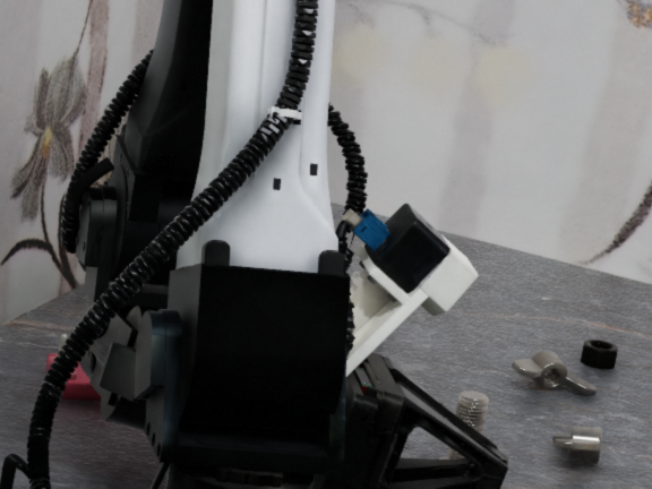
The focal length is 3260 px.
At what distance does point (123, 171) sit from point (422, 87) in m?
0.672

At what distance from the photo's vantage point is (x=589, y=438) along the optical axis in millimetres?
1777

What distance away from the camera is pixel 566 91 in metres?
2.195

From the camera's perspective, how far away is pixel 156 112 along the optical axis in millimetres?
1555

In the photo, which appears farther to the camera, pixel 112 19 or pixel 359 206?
pixel 112 19

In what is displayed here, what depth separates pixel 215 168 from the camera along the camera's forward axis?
143.0cm

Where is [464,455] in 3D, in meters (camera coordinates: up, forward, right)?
(-0.106, 1.634, 0.070)

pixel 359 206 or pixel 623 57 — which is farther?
pixel 623 57

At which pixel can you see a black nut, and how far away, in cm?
(607, 357), 195.0 cm

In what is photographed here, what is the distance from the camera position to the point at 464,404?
1707mm

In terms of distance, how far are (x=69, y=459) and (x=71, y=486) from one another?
38mm

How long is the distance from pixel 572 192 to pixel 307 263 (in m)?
0.799

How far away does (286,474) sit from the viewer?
1.427 meters

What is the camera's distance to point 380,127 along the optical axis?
2.242m

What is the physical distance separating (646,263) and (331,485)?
650mm

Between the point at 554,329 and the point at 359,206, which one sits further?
the point at 554,329

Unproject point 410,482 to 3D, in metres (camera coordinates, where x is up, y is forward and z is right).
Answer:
(-0.120, 1.641, 0.042)

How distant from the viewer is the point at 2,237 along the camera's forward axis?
194.1 cm
